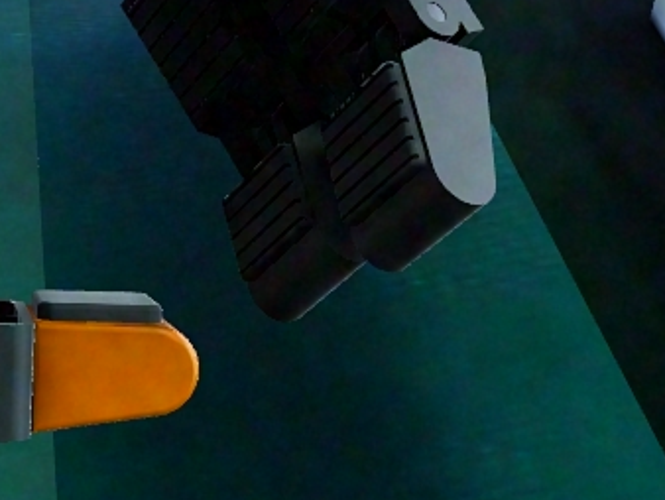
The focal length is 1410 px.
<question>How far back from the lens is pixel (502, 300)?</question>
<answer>Approximately 19.7 inches</answer>
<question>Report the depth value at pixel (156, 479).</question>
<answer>Approximately 16.4 inches</answer>
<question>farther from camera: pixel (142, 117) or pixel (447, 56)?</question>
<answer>Pixel (142, 117)</answer>
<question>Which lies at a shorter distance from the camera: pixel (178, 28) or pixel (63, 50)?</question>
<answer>Pixel (178, 28)</answer>
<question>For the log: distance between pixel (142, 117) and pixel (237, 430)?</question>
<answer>Approximately 7.2 inches</answer>
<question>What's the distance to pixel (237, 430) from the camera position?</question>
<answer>Approximately 17.1 inches</answer>
